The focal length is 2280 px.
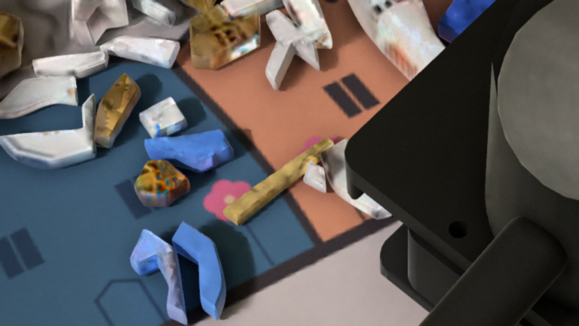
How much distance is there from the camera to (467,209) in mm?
465

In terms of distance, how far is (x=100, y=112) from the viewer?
60.4 cm

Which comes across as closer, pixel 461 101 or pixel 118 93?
pixel 461 101

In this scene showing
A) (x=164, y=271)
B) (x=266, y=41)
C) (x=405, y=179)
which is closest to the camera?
(x=405, y=179)

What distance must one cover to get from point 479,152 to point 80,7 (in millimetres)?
177

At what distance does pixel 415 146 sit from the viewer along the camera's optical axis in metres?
0.473

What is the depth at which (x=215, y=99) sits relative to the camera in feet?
2.013

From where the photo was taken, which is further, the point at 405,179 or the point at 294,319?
the point at 294,319

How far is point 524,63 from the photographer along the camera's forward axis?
403mm

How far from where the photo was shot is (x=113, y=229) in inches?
23.39

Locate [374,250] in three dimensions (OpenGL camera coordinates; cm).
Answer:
(2.2, -2.3, -58.8)

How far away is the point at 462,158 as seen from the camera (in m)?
0.471

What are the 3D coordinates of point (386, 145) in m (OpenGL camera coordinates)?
(0.020, 0.004, -0.473)

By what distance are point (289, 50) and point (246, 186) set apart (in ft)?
0.132

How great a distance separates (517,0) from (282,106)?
5.24 inches

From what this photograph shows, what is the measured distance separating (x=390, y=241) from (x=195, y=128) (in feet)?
0.416

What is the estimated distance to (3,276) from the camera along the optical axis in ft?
1.930
